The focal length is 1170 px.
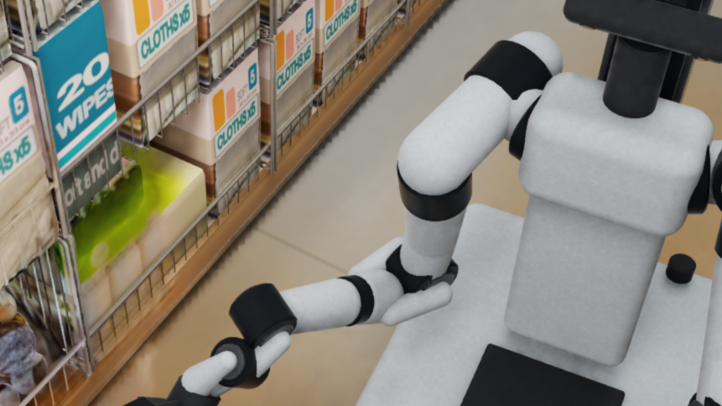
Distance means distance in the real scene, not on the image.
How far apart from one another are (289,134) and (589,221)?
0.780 m

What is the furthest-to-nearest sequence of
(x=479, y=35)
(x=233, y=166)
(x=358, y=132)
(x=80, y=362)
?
1. (x=479, y=35)
2. (x=358, y=132)
3. (x=233, y=166)
4. (x=80, y=362)

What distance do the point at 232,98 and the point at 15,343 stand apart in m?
0.500

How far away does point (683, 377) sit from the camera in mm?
1648

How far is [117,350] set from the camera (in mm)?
1761

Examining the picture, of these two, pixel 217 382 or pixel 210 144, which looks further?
pixel 210 144

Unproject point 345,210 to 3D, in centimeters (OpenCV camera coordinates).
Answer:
(-2.7, 1.4, 213.2)

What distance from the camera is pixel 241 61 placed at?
1794 millimetres

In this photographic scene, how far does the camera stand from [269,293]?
1367 millimetres

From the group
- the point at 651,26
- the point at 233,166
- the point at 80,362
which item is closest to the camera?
the point at 651,26

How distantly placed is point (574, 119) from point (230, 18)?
60.5 cm

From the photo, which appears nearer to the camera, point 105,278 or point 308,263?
point 105,278

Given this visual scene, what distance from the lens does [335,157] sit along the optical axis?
7.322 ft

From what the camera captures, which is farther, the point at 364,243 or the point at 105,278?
the point at 364,243

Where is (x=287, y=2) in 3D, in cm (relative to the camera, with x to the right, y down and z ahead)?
(-11.6, -31.5, 184.7)

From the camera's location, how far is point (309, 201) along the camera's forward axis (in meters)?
2.144

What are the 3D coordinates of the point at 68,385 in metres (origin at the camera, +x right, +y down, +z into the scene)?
(-0.415, 0.258, 1.664)

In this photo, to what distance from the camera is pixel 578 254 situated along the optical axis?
1.452 metres

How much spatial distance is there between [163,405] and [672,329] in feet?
2.527

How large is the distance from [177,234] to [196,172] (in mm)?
100

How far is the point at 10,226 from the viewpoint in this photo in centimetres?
138.7

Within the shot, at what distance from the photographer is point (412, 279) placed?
5.052 feet

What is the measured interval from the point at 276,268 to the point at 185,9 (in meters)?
0.592
